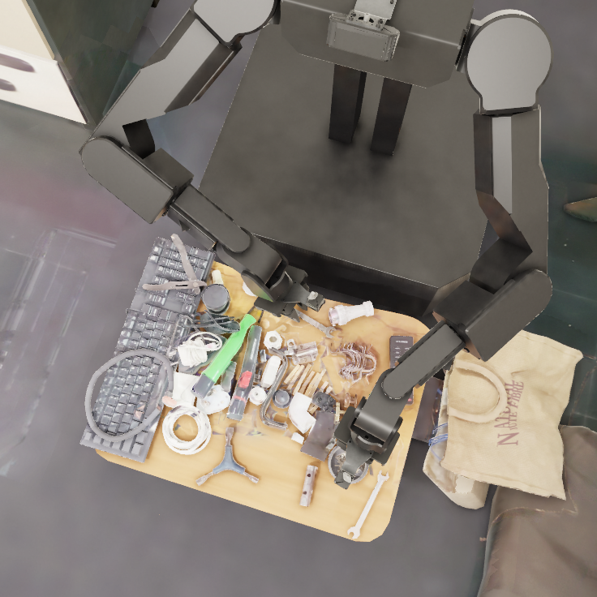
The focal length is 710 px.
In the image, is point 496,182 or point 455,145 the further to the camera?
point 455,145

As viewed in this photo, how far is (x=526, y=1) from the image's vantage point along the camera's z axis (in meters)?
1.958

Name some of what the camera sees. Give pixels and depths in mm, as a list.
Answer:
- black gas lighter [245, 373]: 1364 mm
- beige bag [522, 388]: 1538 mm

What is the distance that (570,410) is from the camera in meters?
1.618

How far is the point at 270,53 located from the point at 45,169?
0.645 m

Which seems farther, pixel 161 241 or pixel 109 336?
pixel 109 336

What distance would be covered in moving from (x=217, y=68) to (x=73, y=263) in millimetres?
783

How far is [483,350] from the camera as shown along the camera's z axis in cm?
113.1

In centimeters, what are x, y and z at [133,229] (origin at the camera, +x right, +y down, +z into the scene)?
(-40.5, -16.8, 174.9)

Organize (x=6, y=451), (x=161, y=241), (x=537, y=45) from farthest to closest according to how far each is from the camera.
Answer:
(x=6, y=451) > (x=161, y=241) > (x=537, y=45)

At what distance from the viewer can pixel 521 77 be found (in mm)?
995

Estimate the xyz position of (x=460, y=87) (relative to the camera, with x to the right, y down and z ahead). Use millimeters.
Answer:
(363, -473, 1595)

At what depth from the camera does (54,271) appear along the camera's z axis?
171.6 cm

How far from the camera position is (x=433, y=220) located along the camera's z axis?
149.7 cm

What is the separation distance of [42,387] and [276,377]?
601 millimetres

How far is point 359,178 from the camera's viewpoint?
152.5cm

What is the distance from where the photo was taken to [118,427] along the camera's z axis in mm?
1346

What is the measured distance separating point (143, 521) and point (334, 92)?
3.235ft
